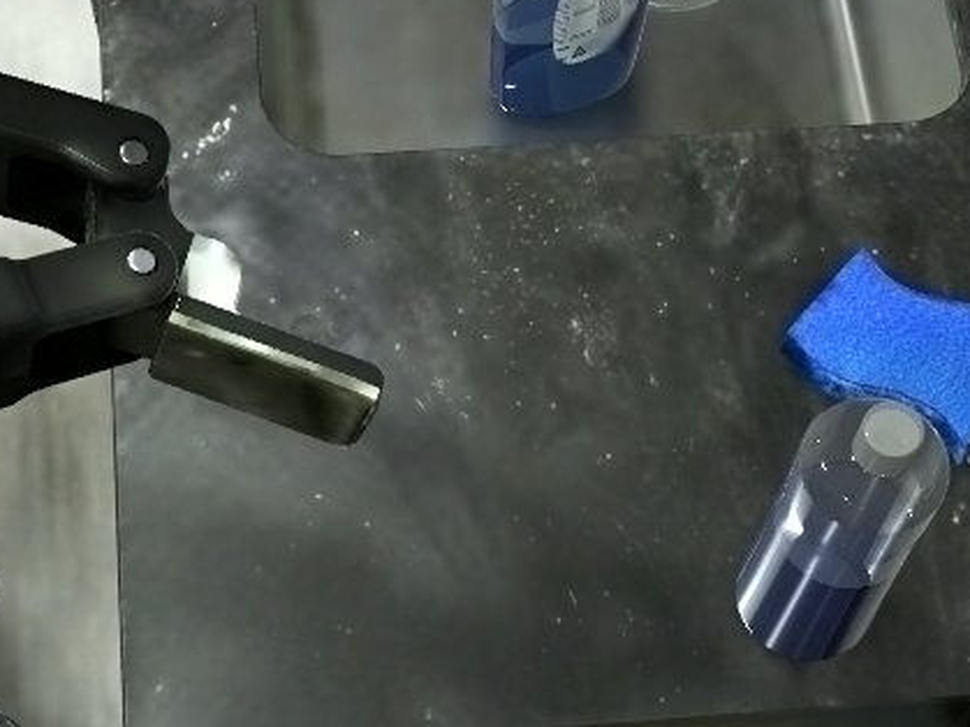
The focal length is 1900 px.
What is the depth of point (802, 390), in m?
0.974
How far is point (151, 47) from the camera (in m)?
1.037
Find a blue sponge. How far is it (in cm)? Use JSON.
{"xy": [850, 348], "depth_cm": 96.0}
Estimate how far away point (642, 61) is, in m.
1.227
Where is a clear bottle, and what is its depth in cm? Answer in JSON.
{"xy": [827, 598], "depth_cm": 84.5}
